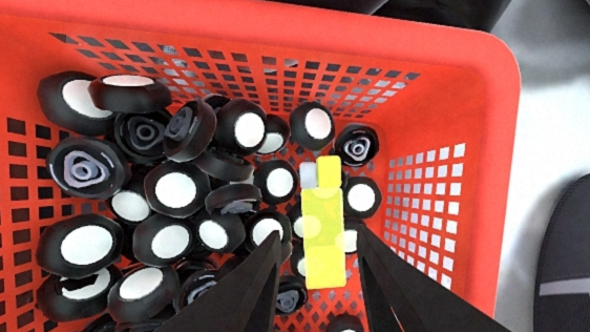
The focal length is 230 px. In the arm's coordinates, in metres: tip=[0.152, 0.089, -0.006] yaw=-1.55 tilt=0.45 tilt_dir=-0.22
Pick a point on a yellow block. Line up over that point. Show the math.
Yellow block: pixel (321, 206)
Where the gripper would land: (313, 223)
Offset right in the image ≈ 0.005 m
Offset up in the image ≈ 0.010 m
Image right, in the arm's axes = (cos(yaw), sin(yaw)) = (cos(-1.55), sin(-1.55)) = (0.021, -1.000)
Image up, in the arm's axes = (-sin(yaw), cos(yaw)) = (1.000, 0.021)
Move = offset right · image right + offset up · image up = 0.005 · (0.021, -1.000) + 0.010 · (1.000, 0.021) = (0.010, -0.005) m
Target = tip + move = (0.152, 0.089) + (0.010, -0.005) = (0.162, 0.084) m
Length of the move = √(0.010² + (-0.005)²) = 0.011 m
Already lined up (within 0.02 m)? 0.011 < 0.02, so yes
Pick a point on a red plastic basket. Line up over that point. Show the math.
Red plastic basket: pixel (466, 62)
Where the gripper would land: (313, 223)
Offset right in the image ≈ 0.060 m
Offset up in the image ≈ 0.077 m
Image right, in the arm's axes = (cos(yaw), sin(yaw)) = (cos(-1.55), sin(-1.55)) = (0.021, -1.000)
Image up, in the arm's axes = (-sin(yaw), cos(yaw)) = (1.000, 0.021)
Move = offset right · image right + offset up · image up = 0.060 · (0.021, -1.000) + 0.077 · (1.000, 0.021) = (0.078, -0.058) m
Target = tip + move = (0.152, 0.089) + (0.078, -0.058) = (0.230, 0.031) m
Length of the move = √(0.078² + (-0.058)²) = 0.097 m
Already lined up (within 0.02 m)? 0.097 ≥ 0.02, so no
